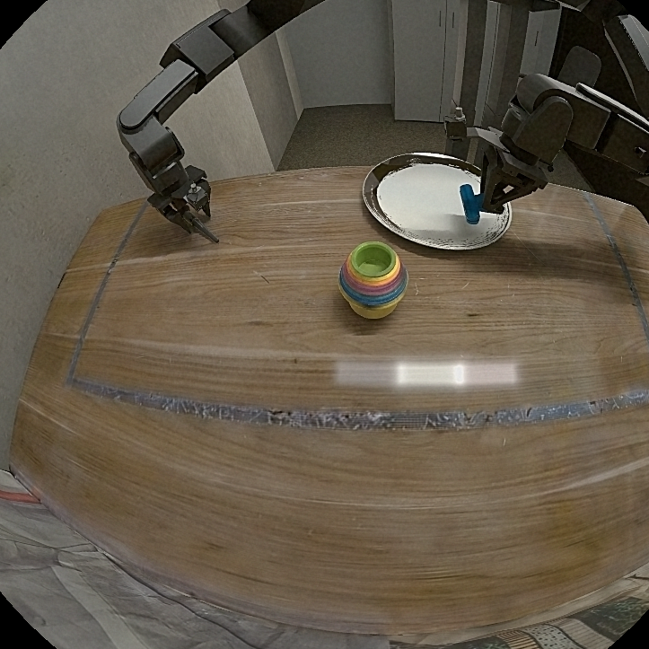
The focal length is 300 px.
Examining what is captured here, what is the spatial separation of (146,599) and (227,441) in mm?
243

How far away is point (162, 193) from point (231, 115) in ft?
4.187

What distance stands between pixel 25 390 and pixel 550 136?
3.324ft

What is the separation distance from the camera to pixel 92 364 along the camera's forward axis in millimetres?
410

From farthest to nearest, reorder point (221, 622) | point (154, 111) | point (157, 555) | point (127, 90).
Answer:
point (127, 90)
point (154, 111)
point (157, 555)
point (221, 622)

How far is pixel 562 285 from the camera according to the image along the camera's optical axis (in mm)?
351

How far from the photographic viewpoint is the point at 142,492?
0.306 meters

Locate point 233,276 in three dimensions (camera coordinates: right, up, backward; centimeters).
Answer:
(-14.1, 7.5, -44.0)

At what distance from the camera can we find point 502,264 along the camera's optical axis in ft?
1.256

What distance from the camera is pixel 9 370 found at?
393 mm

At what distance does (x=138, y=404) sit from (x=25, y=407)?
1.291 ft

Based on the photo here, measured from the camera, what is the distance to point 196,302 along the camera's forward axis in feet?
1.409

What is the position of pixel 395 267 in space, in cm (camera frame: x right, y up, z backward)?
(7.7, 6.2, -31.0)

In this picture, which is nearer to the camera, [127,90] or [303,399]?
[303,399]

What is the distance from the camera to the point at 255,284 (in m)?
0.426

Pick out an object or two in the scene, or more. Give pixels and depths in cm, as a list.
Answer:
- large yellow toy cup (368, 311): 35.1 cm
- green toy cup (376, 257): 34.1 cm

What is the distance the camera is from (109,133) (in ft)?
1.969

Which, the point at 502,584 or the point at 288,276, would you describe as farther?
the point at 288,276
